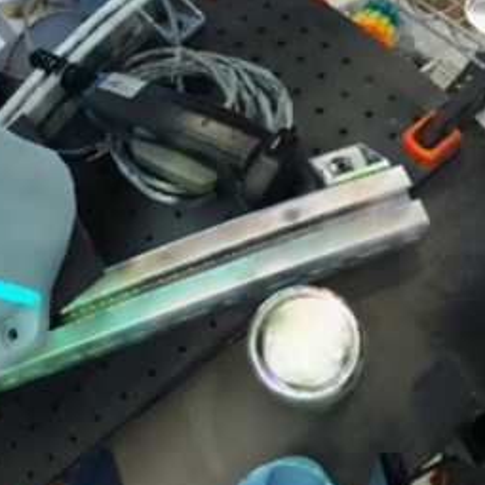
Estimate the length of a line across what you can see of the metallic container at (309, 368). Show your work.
Physical size ≈ 5.7 cm
Edge pixels: (247, 349), (368, 349)
Apparent size = 368 - 247 = 121 px
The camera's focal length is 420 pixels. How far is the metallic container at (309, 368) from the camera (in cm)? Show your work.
Distance = focal length * physical size / apparent size = 420 * 5.7 / 121 = 19.8 cm
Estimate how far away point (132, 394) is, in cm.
25.8
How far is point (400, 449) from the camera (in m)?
0.24
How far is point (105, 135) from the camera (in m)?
0.30
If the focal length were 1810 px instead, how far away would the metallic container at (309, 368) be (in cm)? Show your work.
Distance = focal length * physical size / apparent size = 1810 * 5.7 / 121 = 85.3 cm
